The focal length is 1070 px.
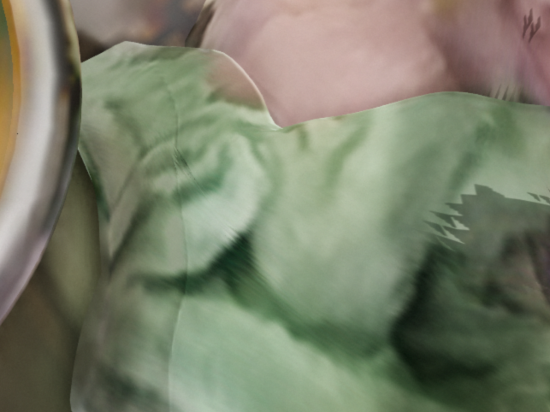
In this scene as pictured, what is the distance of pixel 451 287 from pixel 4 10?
98 millimetres

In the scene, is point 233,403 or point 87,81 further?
point 87,81

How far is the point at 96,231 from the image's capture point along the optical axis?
9.57 inches

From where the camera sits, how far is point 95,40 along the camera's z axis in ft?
0.824

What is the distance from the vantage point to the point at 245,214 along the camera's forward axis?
0.200 meters

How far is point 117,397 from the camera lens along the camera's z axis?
20.6 centimetres

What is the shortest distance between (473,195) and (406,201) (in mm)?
15

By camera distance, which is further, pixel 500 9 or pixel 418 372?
pixel 500 9

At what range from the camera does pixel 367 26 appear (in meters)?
0.230

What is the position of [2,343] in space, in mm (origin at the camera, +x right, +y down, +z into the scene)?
(-61, 31, 235)

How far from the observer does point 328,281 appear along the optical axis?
0.200 m

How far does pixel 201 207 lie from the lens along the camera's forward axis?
0.203 metres

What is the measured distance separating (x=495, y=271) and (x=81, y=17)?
112mm

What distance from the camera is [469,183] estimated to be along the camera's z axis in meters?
0.207

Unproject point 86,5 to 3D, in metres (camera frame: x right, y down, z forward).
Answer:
(-0.044, -0.047, 0.252)
